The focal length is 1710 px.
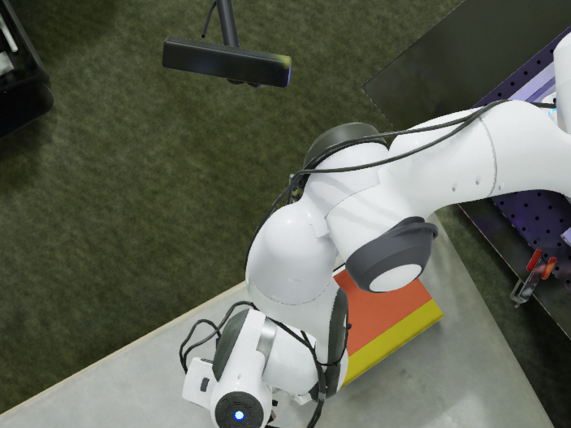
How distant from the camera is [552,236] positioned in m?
2.546

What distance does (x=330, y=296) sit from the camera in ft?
7.364

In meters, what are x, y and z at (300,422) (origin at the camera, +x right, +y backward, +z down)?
(0.024, -2.849, 0.347)

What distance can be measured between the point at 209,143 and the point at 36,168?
344 mm

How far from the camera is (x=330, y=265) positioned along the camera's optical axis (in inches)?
84.61

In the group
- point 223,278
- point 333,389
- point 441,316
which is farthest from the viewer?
point 223,278

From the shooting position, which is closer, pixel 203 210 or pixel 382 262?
pixel 382 262

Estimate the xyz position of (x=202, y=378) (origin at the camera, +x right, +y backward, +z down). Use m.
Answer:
(-0.122, -2.513, 0.242)

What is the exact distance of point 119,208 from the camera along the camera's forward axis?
3345mm

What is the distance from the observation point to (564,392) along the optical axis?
3.268 metres

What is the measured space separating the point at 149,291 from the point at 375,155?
1.298m

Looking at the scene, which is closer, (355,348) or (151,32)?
(355,348)

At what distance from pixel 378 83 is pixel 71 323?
1015mm

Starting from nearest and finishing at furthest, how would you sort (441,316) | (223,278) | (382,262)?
1. (382,262)
2. (441,316)
3. (223,278)

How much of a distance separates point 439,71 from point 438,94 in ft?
0.117

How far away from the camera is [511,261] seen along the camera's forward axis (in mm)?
2561

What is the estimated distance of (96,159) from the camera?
132.08 inches

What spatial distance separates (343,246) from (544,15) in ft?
2.227

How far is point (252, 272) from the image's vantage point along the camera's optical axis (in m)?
2.183

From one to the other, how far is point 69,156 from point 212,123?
0.945 ft

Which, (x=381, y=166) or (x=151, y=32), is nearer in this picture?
(x=381, y=166)

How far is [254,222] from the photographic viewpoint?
10.916ft

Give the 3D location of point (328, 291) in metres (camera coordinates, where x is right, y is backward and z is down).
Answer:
(0.056, -2.233, 0.101)
